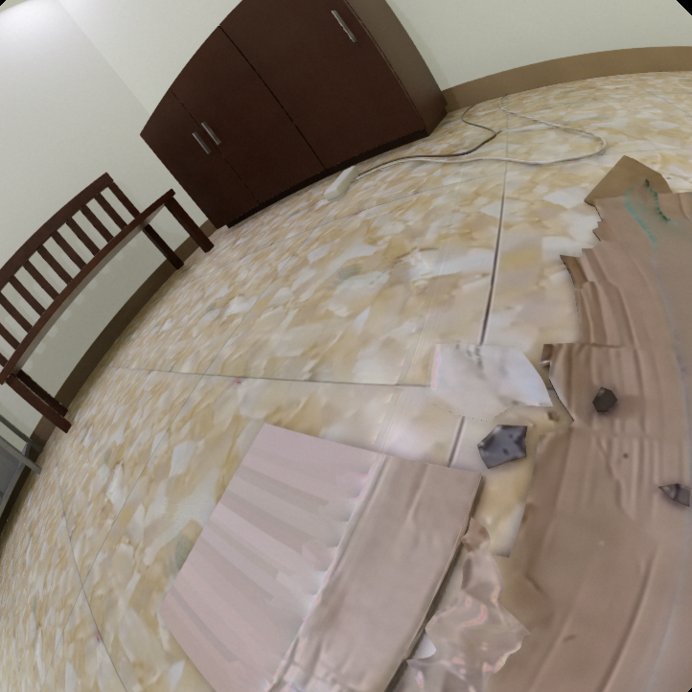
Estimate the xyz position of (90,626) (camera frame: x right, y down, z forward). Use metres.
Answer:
(-0.402, 0.441, 0.280)

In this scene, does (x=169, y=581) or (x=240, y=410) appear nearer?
(x=169, y=581)

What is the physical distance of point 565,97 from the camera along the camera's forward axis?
2.356 feet

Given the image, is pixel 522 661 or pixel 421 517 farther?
pixel 421 517

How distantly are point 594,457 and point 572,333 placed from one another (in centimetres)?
12.3

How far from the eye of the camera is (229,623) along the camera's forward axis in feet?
0.702

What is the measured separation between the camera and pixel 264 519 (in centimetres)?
28.5

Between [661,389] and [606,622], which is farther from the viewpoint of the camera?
[661,389]

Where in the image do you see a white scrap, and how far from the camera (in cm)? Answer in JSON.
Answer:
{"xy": [477, 373], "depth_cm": 28.8}

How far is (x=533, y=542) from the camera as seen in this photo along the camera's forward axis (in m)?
0.165

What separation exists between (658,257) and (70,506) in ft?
3.997

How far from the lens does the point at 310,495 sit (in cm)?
28.0

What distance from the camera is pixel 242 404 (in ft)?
1.514

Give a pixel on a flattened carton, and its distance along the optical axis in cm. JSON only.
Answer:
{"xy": [288, 542], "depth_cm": 25.4}

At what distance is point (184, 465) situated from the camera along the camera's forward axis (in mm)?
438

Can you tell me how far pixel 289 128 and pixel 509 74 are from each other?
96.5cm

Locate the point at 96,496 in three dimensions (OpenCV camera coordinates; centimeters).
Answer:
(-54.7, 32.9, 53.8)

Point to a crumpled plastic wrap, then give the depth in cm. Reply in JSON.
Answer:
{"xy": [464, 672], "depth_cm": 12.2}

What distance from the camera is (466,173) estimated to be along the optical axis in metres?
0.620

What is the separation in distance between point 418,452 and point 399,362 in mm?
113
